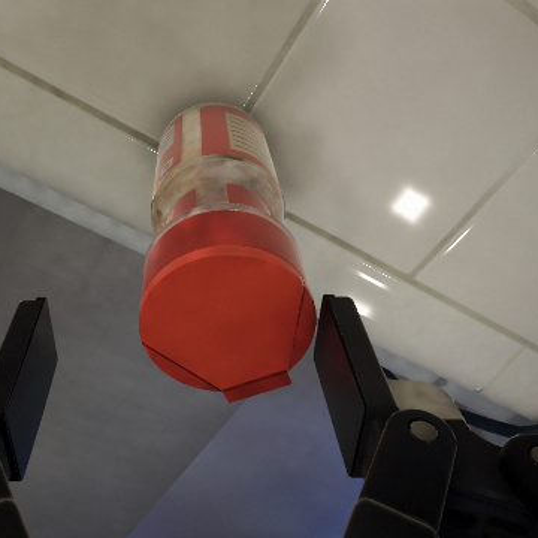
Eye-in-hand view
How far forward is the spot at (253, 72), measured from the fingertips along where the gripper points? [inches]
roughly 4.1in
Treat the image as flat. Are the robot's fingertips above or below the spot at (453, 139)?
below
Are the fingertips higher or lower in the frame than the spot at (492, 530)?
higher
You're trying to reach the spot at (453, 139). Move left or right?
right
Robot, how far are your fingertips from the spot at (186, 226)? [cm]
roughly 2.3cm
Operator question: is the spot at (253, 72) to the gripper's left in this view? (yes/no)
no
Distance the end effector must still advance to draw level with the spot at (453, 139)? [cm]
roughly 10.2cm
